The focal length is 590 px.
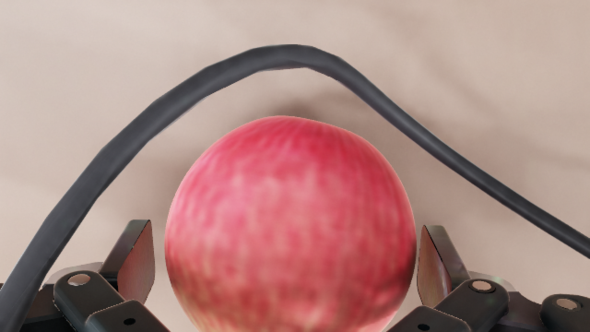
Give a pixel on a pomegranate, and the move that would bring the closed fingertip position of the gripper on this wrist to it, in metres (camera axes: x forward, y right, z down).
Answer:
[335,222], offset (-0.051, 0.014, -0.008)

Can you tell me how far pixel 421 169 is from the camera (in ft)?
0.714

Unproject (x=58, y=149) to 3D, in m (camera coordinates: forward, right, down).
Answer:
(0.215, -0.086, -0.006)

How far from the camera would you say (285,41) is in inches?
8.02

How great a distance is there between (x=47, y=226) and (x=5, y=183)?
0.466 ft

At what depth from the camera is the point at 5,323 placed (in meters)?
0.087

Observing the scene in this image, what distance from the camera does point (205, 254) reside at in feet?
0.509

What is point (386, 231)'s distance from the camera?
0.161 m

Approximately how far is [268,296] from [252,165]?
0.113 feet

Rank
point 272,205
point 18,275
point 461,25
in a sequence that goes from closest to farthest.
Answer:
point 18,275, point 272,205, point 461,25

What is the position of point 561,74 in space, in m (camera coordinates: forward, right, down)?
(0.207, 0.093, -0.032)

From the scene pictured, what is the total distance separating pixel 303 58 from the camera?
0.423 feet

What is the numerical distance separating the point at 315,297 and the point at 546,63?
0.396ft

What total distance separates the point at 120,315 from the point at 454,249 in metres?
0.093

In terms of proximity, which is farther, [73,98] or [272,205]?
[73,98]

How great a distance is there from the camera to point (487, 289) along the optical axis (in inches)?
5.59

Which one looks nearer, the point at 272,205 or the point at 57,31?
the point at 272,205

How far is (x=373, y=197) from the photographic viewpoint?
6.34 inches
